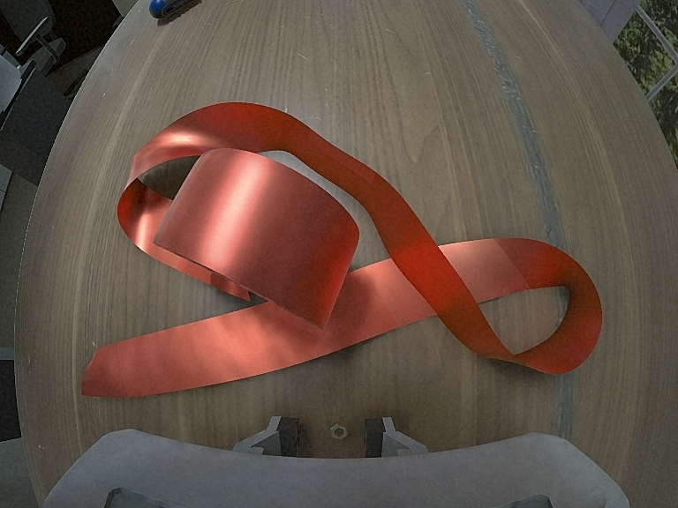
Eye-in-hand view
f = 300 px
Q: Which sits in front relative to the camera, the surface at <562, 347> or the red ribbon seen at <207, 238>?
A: the red ribbon seen at <207, 238>
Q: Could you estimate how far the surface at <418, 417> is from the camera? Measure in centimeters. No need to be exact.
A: 16 centimeters
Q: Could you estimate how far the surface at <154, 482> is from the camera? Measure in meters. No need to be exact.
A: 0.07 meters
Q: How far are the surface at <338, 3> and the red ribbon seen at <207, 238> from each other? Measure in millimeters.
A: 300 millimeters
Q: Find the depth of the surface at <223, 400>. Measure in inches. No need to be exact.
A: 6 inches
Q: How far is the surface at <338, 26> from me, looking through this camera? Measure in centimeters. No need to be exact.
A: 23 centimeters
